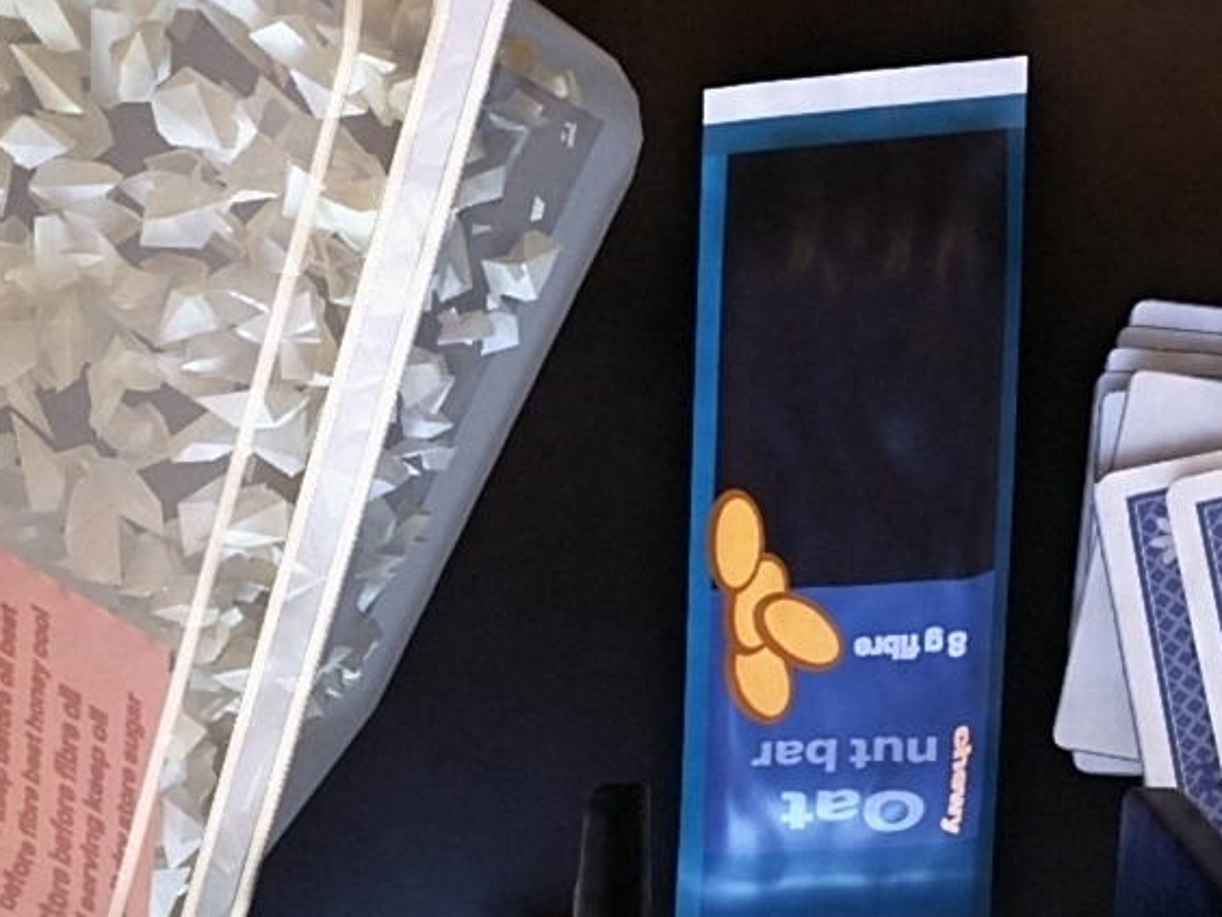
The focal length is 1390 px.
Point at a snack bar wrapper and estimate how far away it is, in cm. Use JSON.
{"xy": [794, 725], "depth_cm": 21.9}
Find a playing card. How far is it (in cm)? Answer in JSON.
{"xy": [1160, 668], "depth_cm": 22.2}
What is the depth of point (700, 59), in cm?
21.9
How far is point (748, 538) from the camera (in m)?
0.213
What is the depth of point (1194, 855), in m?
0.140
